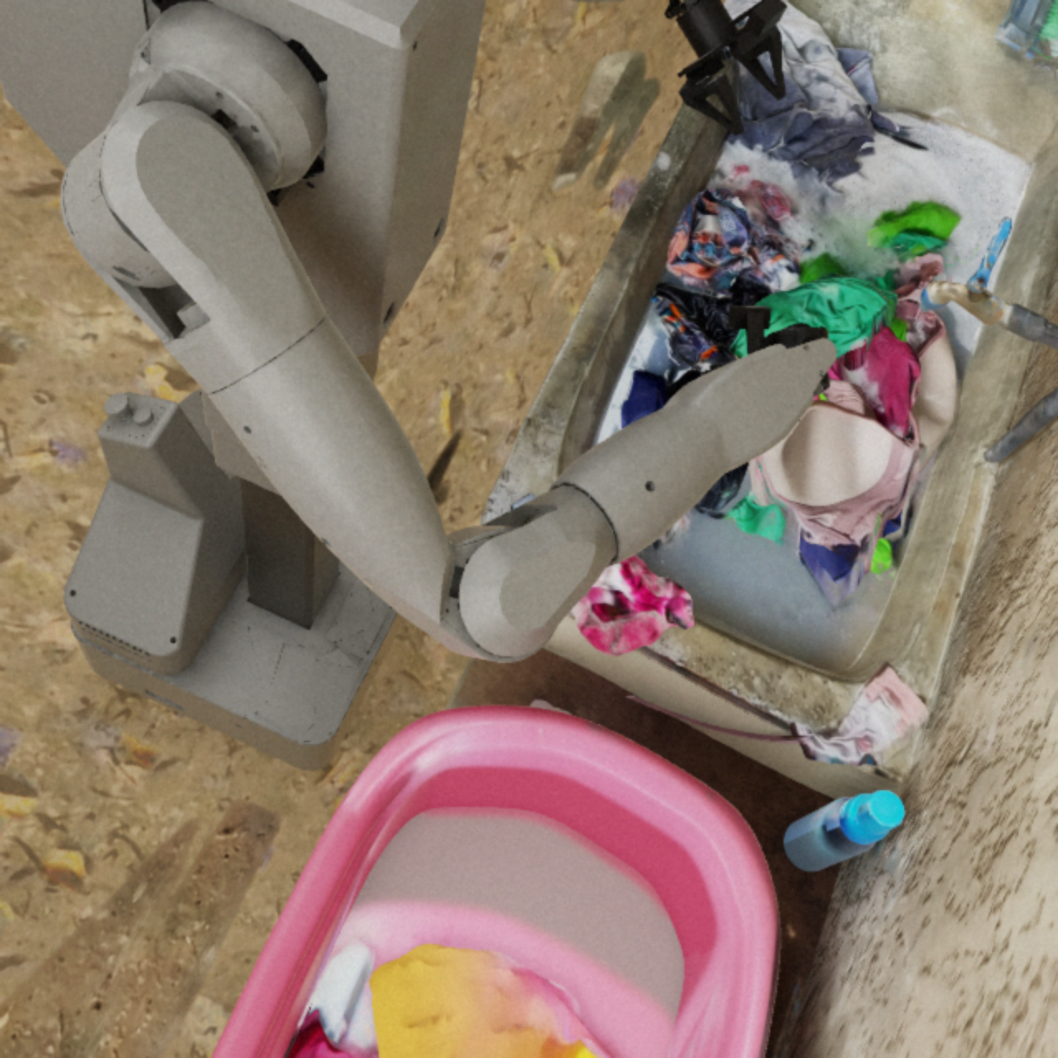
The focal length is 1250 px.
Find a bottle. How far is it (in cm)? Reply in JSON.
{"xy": [822, 848], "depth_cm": 134.9}
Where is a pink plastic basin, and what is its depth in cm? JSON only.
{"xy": [653, 944], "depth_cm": 128.4}
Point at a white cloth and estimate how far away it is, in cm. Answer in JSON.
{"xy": [346, 972], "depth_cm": 121.4}
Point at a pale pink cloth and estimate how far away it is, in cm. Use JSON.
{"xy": [875, 703], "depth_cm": 138.4}
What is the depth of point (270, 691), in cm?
213.5
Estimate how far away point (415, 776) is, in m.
1.205
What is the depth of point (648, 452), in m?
1.143
